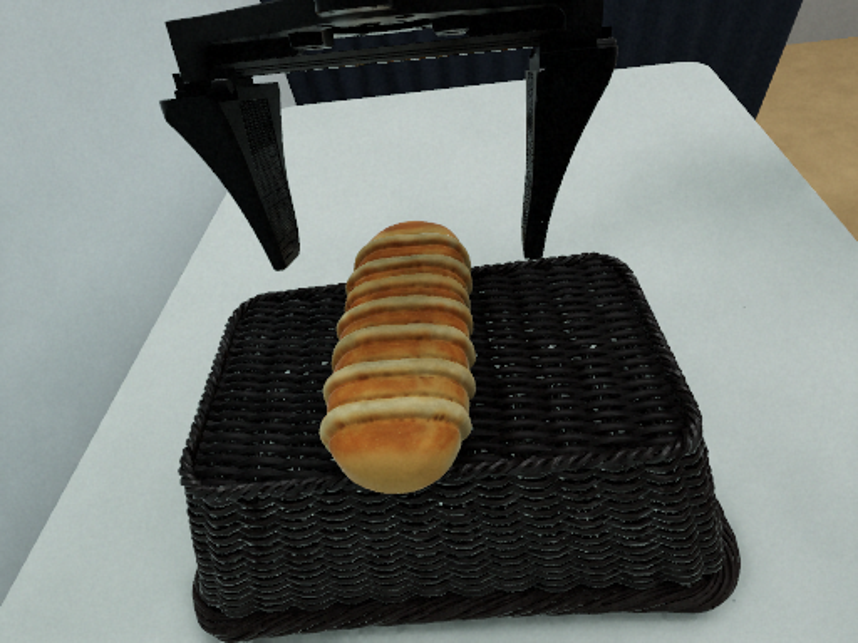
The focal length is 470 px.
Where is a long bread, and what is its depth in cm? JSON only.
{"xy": [421, 404], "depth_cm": 17.3}
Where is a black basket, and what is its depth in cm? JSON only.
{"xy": [322, 593], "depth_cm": 23.3}
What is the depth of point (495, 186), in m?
0.50
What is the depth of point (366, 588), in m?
0.23
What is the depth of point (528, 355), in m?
0.23
